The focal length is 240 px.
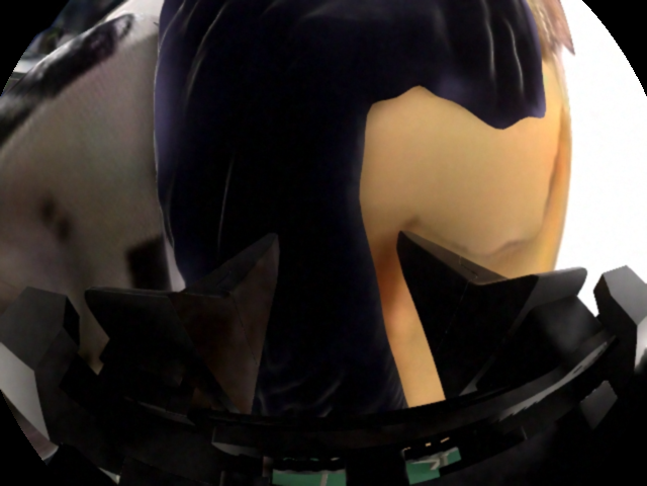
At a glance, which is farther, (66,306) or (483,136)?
(483,136)

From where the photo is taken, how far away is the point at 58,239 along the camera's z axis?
77 mm

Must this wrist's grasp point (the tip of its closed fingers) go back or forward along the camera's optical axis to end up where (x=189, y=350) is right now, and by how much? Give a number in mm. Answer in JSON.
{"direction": "back", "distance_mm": 69}

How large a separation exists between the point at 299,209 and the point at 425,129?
0.086 metres

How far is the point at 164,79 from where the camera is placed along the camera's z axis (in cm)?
10.4

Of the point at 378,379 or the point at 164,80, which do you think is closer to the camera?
the point at 164,80

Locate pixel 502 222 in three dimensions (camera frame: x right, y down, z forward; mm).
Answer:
(117, -14, 130)

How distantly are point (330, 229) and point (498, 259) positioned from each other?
0.119 m

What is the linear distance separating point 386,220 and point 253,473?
0.438 feet

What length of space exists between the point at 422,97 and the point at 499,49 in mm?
71

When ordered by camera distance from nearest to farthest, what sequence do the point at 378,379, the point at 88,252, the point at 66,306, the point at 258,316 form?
1. the point at 66,306
2. the point at 258,316
3. the point at 88,252
4. the point at 378,379

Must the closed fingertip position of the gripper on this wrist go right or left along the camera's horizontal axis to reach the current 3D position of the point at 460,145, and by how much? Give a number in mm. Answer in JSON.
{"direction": "right", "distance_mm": 74}

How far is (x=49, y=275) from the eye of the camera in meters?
0.070

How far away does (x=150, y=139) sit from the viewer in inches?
5.55

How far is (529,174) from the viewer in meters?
0.118

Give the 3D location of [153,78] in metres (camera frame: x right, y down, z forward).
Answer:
(-0.131, -0.126, 0.125)

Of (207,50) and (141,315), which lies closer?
(141,315)

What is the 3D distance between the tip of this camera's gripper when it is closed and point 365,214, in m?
0.038

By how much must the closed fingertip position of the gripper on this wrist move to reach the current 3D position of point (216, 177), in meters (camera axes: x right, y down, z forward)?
(-0.066, -0.036, 0.013)

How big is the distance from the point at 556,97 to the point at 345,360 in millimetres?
243

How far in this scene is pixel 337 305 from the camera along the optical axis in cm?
12.6

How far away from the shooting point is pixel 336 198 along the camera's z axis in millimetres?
117

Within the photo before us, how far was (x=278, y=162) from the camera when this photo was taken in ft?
0.370

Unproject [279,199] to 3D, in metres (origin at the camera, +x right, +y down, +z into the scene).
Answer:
(-0.022, -0.022, 0.120)

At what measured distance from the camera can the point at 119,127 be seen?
0.111 m

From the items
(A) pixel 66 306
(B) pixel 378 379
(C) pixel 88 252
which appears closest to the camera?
(A) pixel 66 306

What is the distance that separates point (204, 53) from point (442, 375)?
18.9 centimetres
